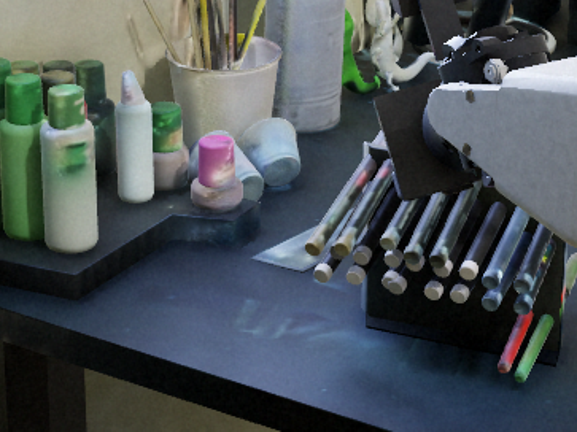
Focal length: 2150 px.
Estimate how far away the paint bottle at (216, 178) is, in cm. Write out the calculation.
Physical span ≈ 5.4 cm
Edge pixels: (216, 135), (216, 209)
Apparent span = 209 − 135 = 74 px
Distance = focal length × physical span ÷ apparent span = 2150 × 5.4 ÷ 74 = 156.9 cm
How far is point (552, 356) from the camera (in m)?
1.41
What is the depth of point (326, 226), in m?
1.36
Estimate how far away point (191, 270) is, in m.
1.52
